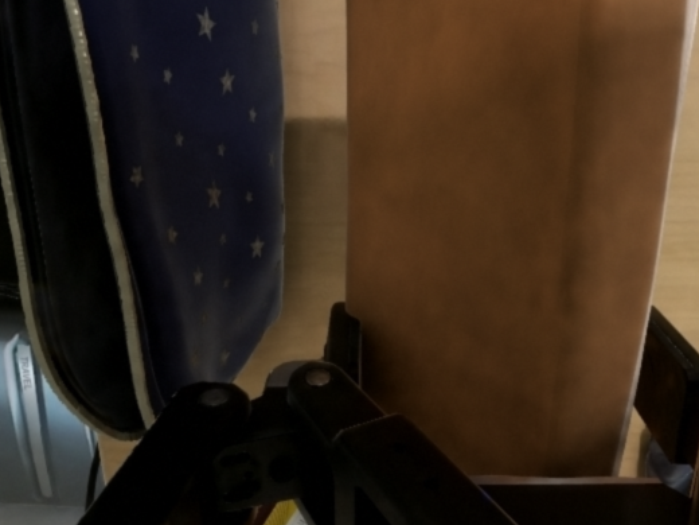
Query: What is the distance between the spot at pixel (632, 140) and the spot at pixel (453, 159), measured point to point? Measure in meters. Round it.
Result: 0.03 m
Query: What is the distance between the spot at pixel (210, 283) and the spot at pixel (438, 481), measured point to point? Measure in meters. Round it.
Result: 0.13 m
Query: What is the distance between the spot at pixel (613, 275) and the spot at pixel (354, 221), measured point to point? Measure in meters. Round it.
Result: 0.06 m
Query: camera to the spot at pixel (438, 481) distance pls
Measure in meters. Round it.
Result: 0.09 m
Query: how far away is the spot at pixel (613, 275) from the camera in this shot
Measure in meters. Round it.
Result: 0.10 m
